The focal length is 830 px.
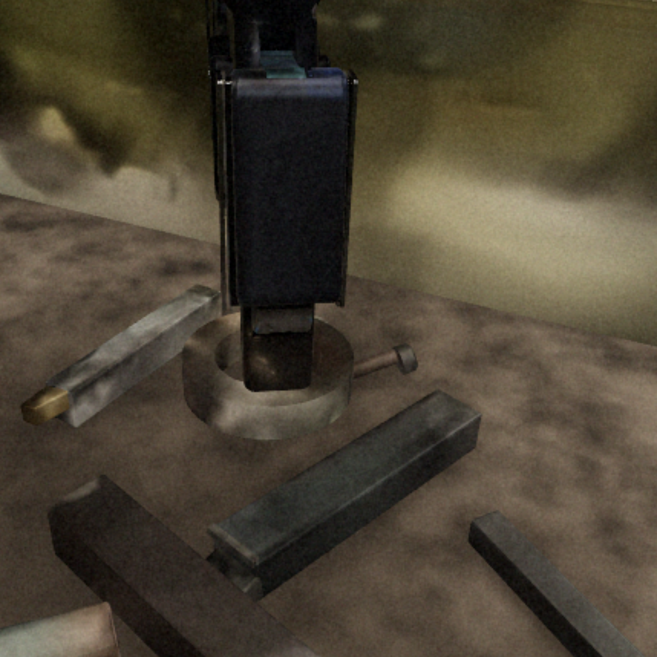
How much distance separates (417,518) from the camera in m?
0.270

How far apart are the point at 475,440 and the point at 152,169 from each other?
224 millimetres

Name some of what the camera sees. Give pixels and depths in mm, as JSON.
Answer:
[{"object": "small grey bar", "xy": [522, 568], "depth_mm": 239}]

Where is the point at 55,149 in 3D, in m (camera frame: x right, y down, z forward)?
(-0.144, -0.094, 0.438)

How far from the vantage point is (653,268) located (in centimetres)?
35.0

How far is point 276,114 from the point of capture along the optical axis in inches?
7.52

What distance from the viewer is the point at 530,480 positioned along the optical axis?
11.36 inches

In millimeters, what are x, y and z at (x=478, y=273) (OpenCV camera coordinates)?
(68, -25, 381)

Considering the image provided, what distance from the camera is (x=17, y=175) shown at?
457 millimetres

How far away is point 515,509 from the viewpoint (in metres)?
0.276

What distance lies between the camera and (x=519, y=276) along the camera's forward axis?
0.374m

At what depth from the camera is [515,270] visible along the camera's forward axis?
0.373 m
